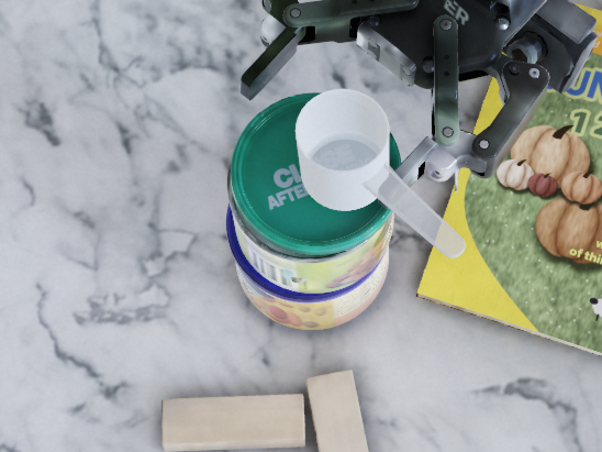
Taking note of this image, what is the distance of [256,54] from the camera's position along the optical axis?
1.676 metres

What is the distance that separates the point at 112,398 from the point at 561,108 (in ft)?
0.965

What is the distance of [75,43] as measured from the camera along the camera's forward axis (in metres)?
1.682

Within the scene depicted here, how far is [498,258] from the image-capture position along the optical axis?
1.622m

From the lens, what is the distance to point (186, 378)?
1.615 meters

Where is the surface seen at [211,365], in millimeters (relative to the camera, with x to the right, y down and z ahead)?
(-48, 75, 1617)

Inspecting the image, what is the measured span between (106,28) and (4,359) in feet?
0.657

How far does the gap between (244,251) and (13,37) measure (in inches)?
8.63

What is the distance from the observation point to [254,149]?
1.518 metres

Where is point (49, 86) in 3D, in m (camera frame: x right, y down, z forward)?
(-0.140, -0.078, 1.674)

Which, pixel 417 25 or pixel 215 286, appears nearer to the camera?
pixel 417 25

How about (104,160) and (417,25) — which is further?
(104,160)

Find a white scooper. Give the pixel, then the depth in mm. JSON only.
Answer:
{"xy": [335, 150], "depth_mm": 1516}

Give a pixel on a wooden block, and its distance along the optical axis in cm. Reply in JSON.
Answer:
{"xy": [333, 410], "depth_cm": 159.0}

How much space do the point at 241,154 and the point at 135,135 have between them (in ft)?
0.527

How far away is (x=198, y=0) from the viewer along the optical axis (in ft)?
5.539

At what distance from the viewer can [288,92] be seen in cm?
166.8

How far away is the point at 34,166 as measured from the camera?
1658mm
